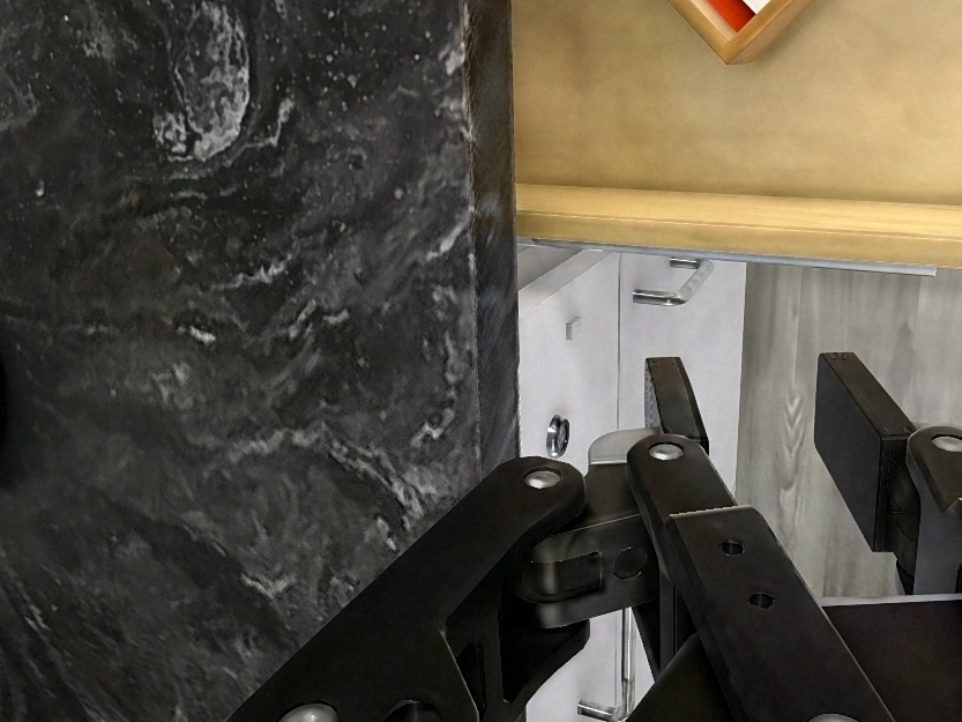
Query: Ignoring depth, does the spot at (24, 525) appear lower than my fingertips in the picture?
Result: yes
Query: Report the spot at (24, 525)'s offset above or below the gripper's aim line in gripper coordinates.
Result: down 6.7 inches
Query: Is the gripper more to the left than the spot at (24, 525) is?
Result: no
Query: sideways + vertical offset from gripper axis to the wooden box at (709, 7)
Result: right 1.0 inches and up 3.2 inches
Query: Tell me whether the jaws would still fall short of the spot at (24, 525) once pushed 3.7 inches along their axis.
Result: yes
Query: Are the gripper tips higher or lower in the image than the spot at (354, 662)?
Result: higher
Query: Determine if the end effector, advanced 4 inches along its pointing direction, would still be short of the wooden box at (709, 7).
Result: yes
